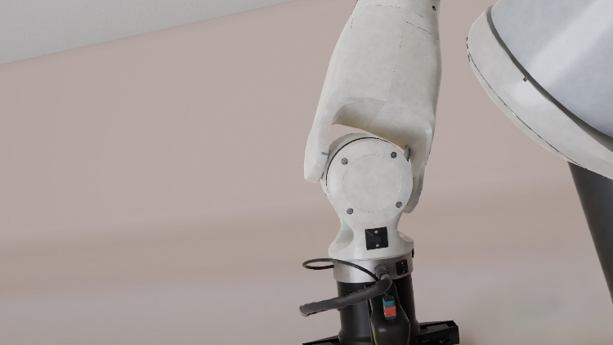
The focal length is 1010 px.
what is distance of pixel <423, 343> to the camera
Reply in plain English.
It's 953 millimetres away.
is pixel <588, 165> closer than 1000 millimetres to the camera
yes
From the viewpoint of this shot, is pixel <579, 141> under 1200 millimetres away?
yes
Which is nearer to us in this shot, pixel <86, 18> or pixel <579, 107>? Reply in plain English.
The nearer one is pixel <579, 107>.
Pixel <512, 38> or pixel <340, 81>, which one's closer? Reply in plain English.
Pixel <512, 38>, it seems.
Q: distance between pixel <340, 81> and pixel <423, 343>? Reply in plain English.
Somewhere around 260 millimetres.
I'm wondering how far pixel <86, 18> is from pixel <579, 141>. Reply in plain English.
1517 millimetres
